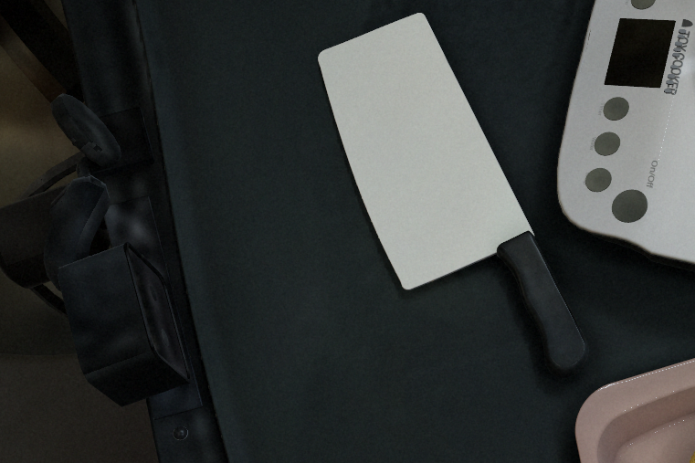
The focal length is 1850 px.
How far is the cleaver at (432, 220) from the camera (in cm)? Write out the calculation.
Real span: about 5.2 cm
Endpoints: (382, 245), (508, 183)
Span in the image = sqrt((508 - 382)^2 + (245 - 183)^2) = 140 px
Distance from the camera = focal length * real span / span in the image = 1850 * 5.2 / 140 = 68.7 cm
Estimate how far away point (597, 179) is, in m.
0.662
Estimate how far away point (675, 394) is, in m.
0.649
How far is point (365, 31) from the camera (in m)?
0.715
